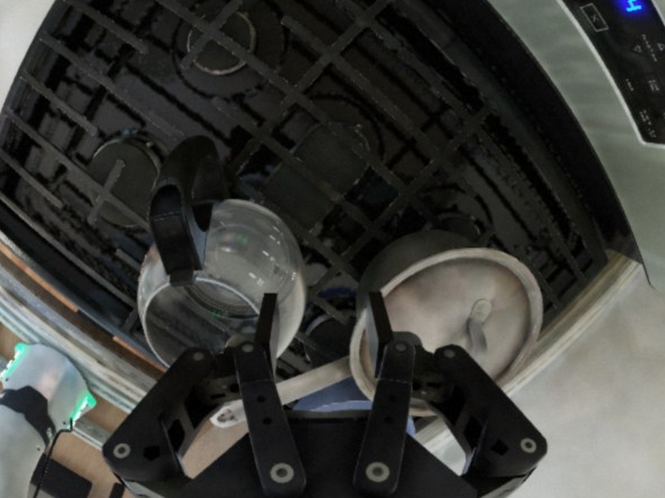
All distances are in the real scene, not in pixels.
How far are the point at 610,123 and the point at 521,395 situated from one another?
1.451 ft

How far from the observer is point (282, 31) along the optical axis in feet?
1.100

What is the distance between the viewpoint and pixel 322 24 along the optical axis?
339mm

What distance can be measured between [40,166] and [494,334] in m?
0.569

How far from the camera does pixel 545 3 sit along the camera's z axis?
0.566 ft

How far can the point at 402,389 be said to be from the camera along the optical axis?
105mm

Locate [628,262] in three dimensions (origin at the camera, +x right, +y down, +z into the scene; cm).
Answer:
(49.5, 1.4, 45.2)

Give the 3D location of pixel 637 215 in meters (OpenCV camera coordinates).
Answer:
(0.313, -0.039, 0.271)

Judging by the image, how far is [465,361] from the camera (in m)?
0.122

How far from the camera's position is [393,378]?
0.378 ft

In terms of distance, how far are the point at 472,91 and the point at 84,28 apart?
45.6 centimetres

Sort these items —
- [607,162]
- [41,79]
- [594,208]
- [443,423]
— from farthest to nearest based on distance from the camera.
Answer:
[443,423] > [594,208] > [41,79] > [607,162]

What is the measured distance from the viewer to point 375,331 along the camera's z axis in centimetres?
14.6

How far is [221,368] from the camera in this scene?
0.407 ft

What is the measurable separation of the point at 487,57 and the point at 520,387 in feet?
1.606

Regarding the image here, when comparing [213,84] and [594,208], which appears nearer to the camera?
[213,84]

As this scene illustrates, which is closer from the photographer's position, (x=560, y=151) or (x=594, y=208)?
(x=560, y=151)

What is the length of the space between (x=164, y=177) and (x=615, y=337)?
0.603m

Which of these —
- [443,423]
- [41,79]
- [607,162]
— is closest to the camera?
[607,162]

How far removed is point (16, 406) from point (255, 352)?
0.520m

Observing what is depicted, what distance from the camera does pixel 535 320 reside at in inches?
12.09

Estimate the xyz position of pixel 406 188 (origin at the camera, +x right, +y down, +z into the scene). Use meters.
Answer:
(0.075, -0.062, 0.352)
